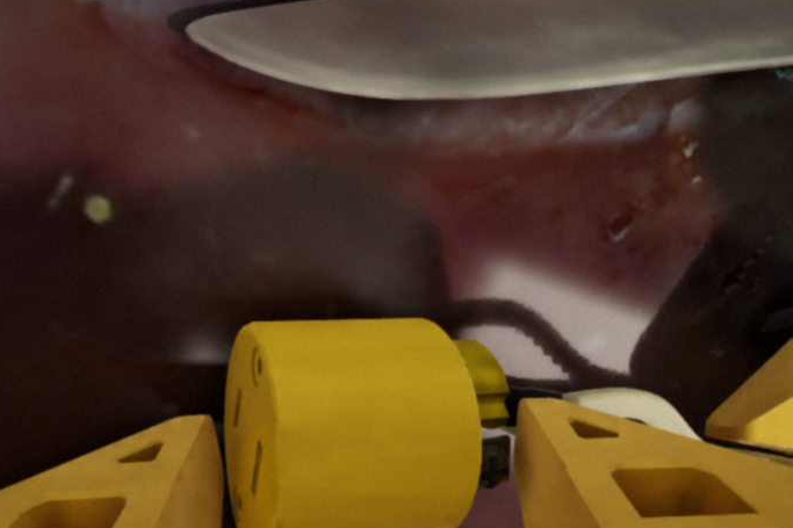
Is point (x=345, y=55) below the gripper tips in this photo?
No
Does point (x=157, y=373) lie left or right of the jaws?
Left
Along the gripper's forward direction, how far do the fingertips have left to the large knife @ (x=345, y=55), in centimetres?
2.7 cm
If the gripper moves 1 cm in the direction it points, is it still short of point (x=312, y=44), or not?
Yes
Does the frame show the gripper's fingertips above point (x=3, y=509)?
Yes
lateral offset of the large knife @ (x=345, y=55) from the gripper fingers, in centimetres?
0.3 cm to the left
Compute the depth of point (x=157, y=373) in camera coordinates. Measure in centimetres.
9.9 cm
